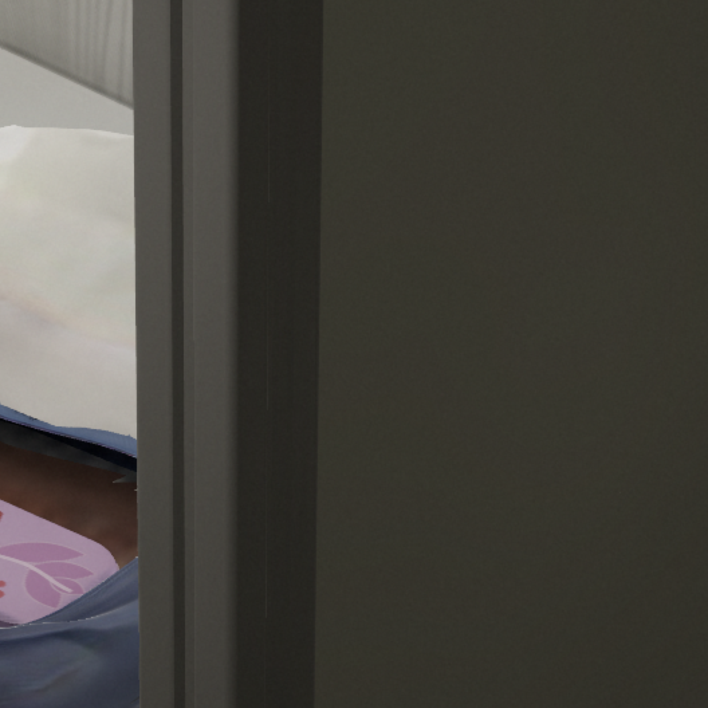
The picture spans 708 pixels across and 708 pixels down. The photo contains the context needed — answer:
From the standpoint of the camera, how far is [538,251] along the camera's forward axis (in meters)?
1.55

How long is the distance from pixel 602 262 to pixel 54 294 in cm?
90.4

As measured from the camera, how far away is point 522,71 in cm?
150.7

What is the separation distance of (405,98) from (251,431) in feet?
0.35

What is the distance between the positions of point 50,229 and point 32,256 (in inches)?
0.90

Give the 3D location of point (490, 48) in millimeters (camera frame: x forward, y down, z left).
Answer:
(1489, -90, -40)

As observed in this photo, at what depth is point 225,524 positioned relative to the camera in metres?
1.48

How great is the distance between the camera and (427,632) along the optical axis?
1.59m

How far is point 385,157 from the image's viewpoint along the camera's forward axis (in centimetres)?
146.8

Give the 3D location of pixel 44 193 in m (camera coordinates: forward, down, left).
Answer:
(2.520, -0.080, 0.154)

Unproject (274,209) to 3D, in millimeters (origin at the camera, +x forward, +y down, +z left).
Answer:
(1437, -41, 23)

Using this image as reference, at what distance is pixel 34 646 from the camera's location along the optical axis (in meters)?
2.24

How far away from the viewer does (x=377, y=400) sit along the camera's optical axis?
4.966 ft

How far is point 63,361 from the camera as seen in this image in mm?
2427

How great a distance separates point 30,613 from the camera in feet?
7.61

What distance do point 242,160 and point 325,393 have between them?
108mm

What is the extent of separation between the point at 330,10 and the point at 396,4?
30 millimetres
